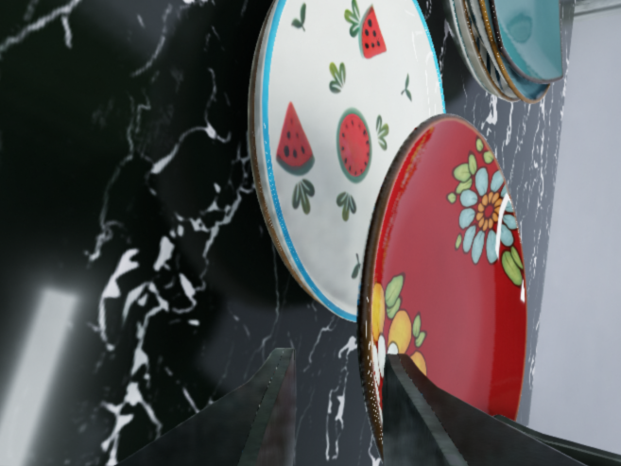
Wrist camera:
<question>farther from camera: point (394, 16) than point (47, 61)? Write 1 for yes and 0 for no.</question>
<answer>1</answer>
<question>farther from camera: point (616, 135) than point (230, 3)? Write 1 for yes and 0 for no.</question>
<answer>1</answer>
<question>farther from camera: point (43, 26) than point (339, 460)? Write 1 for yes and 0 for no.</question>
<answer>0</answer>
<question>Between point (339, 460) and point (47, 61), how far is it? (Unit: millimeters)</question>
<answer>about 279 mm</answer>
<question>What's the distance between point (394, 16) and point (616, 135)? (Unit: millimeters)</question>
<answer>about 588 mm</answer>
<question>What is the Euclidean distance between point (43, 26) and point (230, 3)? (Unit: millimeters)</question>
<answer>about 98 mm</answer>
